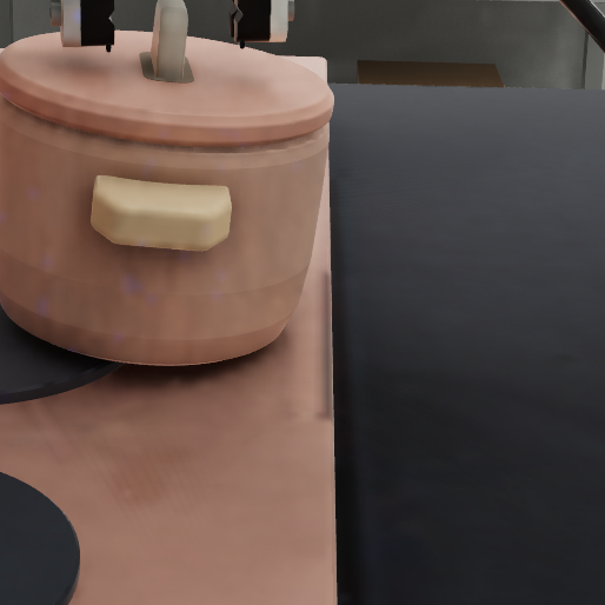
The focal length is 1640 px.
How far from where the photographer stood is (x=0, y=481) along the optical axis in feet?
1.31

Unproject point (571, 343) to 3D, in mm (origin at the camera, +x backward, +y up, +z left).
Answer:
(-592, -14, -95)

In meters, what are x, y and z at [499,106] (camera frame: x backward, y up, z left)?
(-0.889, 0.106, -0.107)

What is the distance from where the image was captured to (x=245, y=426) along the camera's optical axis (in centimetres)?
43.9

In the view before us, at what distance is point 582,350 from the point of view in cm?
58.6

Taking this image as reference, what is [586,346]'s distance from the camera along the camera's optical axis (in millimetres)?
589

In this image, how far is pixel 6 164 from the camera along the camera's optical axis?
45.1 cm

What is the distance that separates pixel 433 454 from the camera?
50.9 cm

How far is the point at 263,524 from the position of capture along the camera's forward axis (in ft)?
1.29

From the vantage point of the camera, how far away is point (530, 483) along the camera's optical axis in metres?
0.49

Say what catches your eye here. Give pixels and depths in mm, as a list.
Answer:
- pink pot lid [208, 82]: 460 mm
